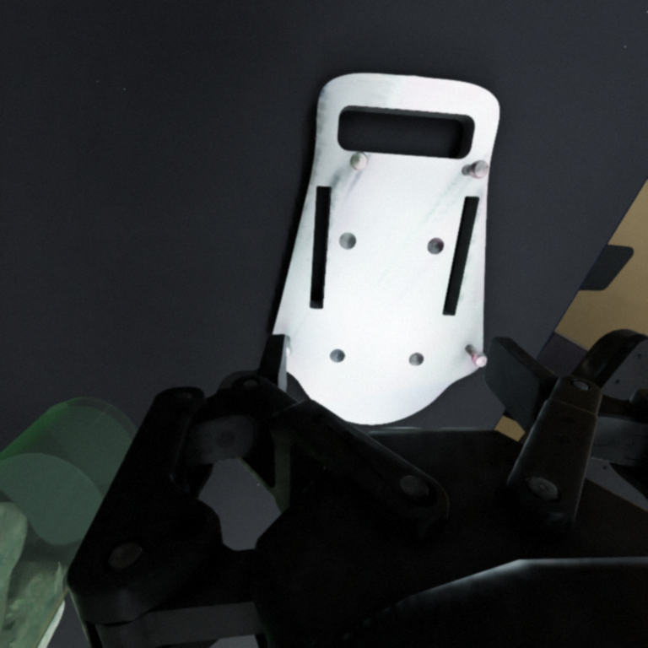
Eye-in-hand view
Work out how far left or right the surface at (326,78) is from the claw.
(A) left by 2.0 cm (B) right by 2.0 cm
=> A
The surface at (390,310) left of the gripper?
(A) No (B) Yes
=> A
In the wrist cam view, is the surface at (326,78) up or down from where the gripper points, and by how much?
(A) down by 13.4 cm (B) up by 13.4 cm
=> B
Still short of the surface at (326,78) after the jaws advance 23 cm straight ahead?
(A) Yes (B) No
=> B
